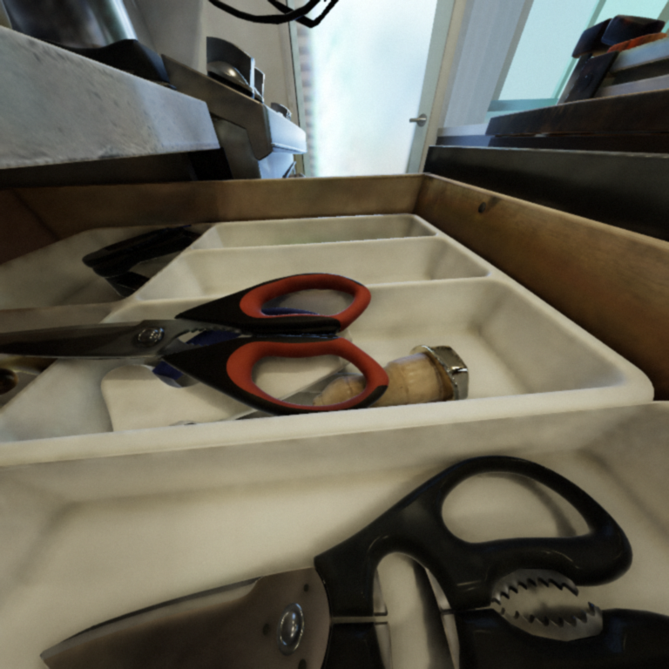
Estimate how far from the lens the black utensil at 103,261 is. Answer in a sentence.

I'd estimate 0.206 m.

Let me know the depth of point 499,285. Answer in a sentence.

The depth is 0.145 m.

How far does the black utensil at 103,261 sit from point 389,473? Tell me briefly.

Approximately 0.323 m.

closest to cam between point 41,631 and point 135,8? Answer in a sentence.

That would be point 41,631.

